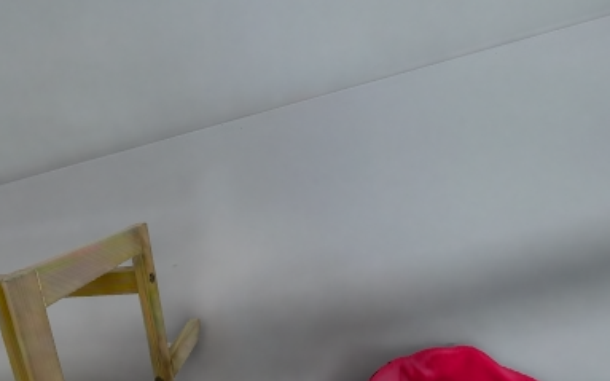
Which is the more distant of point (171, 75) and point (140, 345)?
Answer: It's point (171, 75).
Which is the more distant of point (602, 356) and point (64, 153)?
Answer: It's point (64, 153).
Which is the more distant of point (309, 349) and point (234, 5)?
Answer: It's point (234, 5).
